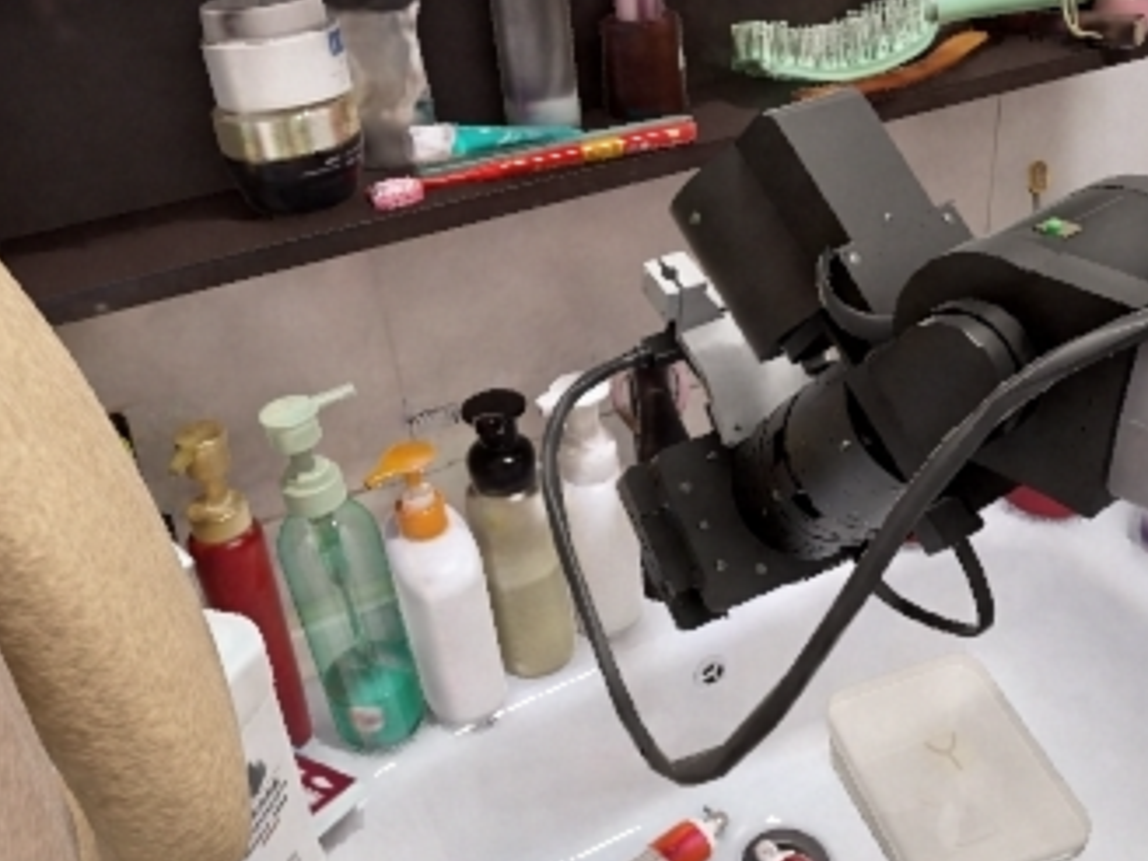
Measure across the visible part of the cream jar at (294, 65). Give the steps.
Real span ≈ 6.8 cm
Edge pixels: (210, 81), (345, 57)
Span in the image = √((345 − 210)² + (81 − 57)²) = 137 px
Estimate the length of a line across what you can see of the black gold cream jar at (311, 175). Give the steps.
Real span ≈ 6.3 cm
Edge pixels: (238, 187), (359, 168)
Span in the image = √((359 − 238)² + (187 − 168)²) = 122 px
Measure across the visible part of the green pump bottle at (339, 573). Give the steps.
Real span ≈ 6.0 cm
Edge pixels: (287, 585), (387, 563)
Span in the image = √((387 − 287)² + (585 − 563)²) = 102 px
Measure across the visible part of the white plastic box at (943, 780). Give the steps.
Real span ≈ 13.2 cm
Edge pixels: (868, 826), (1028, 730)
Span in the image = √((1028 − 868)² + (826 − 730)²) = 187 px
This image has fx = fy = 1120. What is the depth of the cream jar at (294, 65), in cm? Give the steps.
Distance = focal length × real span / span in the image = 1120 × 6.8 / 137 = 55.6 cm
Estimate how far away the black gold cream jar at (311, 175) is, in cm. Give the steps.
Distance = focal length × real span / span in the image = 1120 × 6.3 / 122 = 57.8 cm
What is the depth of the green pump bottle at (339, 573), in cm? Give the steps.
Distance = focal length × real span / span in the image = 1120 × 6.0 / 102 = 65.9 cm
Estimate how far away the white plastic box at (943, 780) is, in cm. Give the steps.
Distance = focal length × real span / span in the image = 1120 × 13.2 / 187 = 79.1 cm
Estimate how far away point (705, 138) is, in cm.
64.0
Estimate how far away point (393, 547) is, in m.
0.706
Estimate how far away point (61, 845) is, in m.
0.245
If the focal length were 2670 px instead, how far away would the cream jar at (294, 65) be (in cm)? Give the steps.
Distance = focal length × real span / span in the image = 2670 × 6.8 / 137 = 132.5 cm
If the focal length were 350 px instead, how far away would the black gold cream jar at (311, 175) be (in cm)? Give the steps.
Distance = focal length × real span / span in the image = 350 × 6.3 / 122 = 18.1 cm
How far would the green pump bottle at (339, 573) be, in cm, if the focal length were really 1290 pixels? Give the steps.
Distance = focal length × real span / span in the image = 1290 × 6.0 / 102 = 75.9 cm
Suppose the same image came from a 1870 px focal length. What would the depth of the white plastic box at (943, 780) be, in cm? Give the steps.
Distance = focal length × real span / span in the image = 1870 × 13.2 / 187 = 132.0 cm
